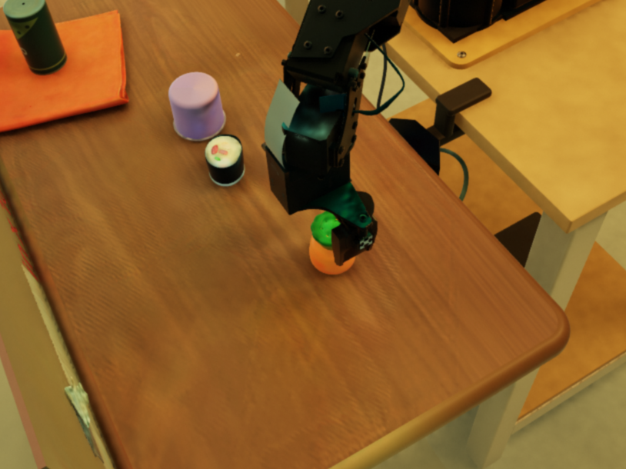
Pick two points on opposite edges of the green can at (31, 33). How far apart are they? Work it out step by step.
True size ≈ 4.0 cm
Endpoints: (16, 40), (55, 24)
Size in pixels = √((55 − 16)² + (40 − 24)²) = 42 px
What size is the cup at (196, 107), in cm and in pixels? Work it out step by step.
True size ≈ 6.3 cm
Endpoints: (190, 73), (203, 140)
Size in pixels = √((203 − 190)² + (140 − 73)²) = 68 px
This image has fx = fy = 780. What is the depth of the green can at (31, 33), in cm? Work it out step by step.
Depth = focal length × true size / size in pixels = 780 × 4.0 / 42 = 74.3 cm
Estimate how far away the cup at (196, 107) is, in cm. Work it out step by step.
Depth = focal length × true size / size in pixels = 780 × 6.3 / 68 = 72.3 cm
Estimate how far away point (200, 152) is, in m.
0.710
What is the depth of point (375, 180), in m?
0.671
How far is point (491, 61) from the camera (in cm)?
76.3
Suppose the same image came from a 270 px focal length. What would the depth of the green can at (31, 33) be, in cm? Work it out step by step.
Depth = focal length × true size / size in pixels = 270 × 4.0 / 42 = 25.7 cm
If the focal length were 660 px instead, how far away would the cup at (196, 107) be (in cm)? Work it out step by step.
Depth = focal length × true size / size in pixels = 660 × 6.3 / 68 = 61.1 cm
